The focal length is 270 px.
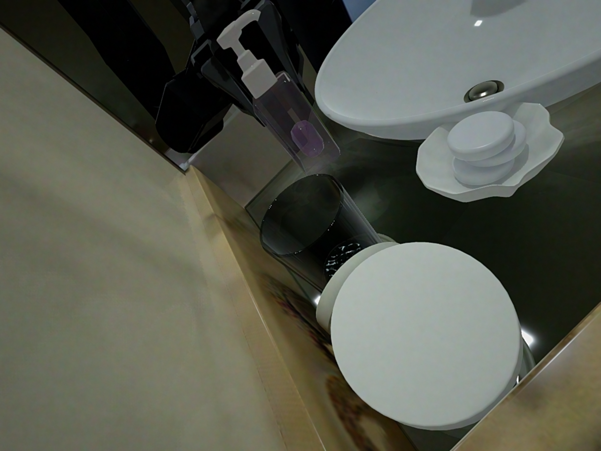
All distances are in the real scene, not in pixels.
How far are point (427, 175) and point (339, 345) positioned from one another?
175 millimetres

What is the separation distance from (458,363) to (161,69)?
0.657m

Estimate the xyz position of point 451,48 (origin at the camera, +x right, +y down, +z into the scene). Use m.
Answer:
(0.265, -0.310, 0.482)

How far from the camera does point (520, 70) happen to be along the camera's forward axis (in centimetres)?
40.3

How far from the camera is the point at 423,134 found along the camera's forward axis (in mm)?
288

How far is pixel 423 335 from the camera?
0.118m

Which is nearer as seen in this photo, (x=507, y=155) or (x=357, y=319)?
(x=357, y=319)

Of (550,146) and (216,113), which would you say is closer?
(550,146)

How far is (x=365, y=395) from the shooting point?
0.388 feet

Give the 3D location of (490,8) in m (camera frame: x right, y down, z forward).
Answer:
(0.312, -0.356, 0.450)

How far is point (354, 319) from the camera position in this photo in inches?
5.54

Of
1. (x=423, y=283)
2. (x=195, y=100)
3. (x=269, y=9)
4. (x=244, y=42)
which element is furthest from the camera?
(x=195, y=100)

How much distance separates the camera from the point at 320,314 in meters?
0.179

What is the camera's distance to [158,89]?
551 mm

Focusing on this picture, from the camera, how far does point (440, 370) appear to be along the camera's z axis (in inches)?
4.26

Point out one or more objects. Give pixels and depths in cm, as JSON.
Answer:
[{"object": "soap pump bottle", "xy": [297, 133], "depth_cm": 25.6}, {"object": "round soap", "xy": [489, 127], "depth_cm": 20.6}]

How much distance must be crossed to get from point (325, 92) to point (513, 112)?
275 millimetres
